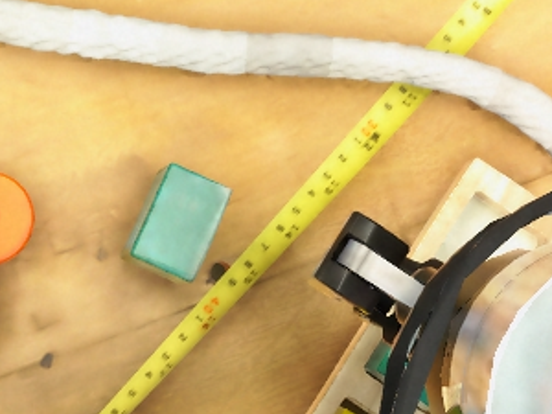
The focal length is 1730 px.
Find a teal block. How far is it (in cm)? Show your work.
Position in the image: (197, 201)
Endpoints: (155, 273), (198, 174)
Span in the image = sqrt((198 - 155)^2 + (273 - 174)^2) = 108 px
True span ≈ 4.3 cm
Distance from the camera = focal length * true span / span in the image = 1730 * 4.3 / 108 = 68.9 cm
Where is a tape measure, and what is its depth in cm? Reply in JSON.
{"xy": [394, 116], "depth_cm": 73.1}
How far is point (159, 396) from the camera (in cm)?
69.8
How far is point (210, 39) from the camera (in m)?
0.70
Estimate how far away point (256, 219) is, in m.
0.71
